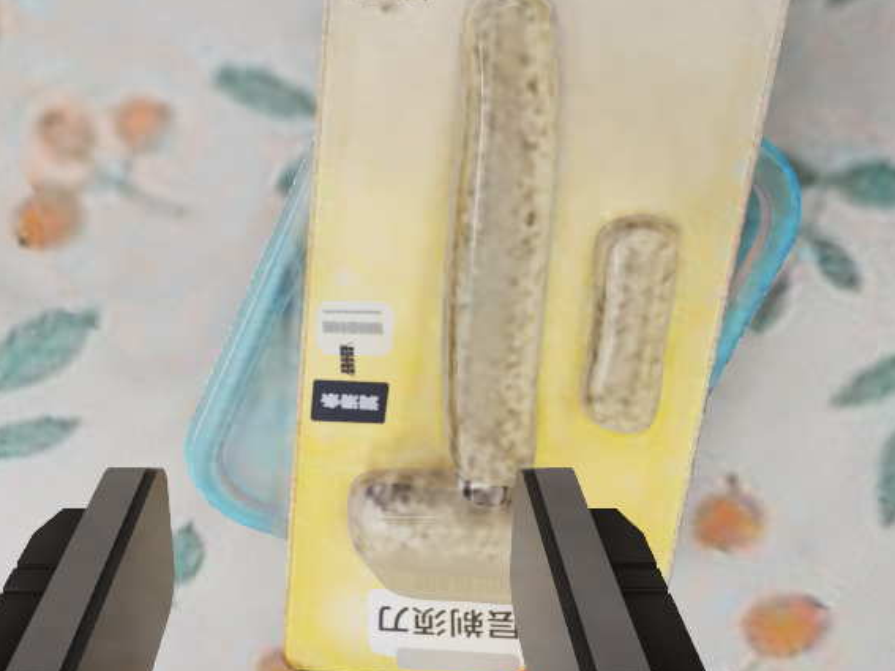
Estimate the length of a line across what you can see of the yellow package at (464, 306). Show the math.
True size ≈ 9.8 cm
Edge pixels: (304, 296), (722, 324)
Apparent size = sqrt((722 - 304)^2 + (324 - 296)^2) = 419 px
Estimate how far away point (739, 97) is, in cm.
20.5
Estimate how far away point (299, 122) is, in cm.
25.9
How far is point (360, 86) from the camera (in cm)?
20.4
